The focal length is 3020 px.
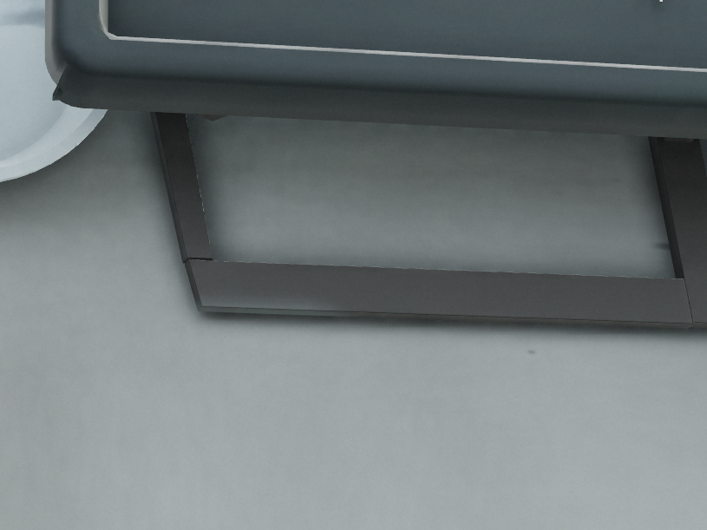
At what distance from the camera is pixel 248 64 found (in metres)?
0.966

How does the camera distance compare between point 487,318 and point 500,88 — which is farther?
point 487,318

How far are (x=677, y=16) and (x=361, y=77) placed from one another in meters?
0.127

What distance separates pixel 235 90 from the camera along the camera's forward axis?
0.972 meters

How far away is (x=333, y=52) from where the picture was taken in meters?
0.973

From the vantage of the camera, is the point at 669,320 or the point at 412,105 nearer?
the point at 412,105

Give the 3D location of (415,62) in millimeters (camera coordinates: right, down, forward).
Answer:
(20, -66, 979)

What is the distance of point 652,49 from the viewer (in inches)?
40.55

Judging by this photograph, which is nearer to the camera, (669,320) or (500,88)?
(500,88)

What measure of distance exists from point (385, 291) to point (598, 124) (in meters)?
0.094

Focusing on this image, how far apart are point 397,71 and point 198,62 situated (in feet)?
0.215

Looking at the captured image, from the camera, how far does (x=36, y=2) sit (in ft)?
3.418

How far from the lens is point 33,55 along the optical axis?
1.037 metres

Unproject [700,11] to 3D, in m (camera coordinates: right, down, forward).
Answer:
(0.119, -0.087, 1.037)

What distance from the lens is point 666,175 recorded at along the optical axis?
3.520 ft

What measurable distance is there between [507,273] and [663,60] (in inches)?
3.62

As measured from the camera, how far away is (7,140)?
3.374 ft

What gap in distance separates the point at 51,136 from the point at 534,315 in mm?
178

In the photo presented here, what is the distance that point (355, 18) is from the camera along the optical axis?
3.306ft

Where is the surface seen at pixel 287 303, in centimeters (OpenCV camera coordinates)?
(-2.2, 1.3, 103.1)

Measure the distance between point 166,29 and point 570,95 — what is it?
0.134 m
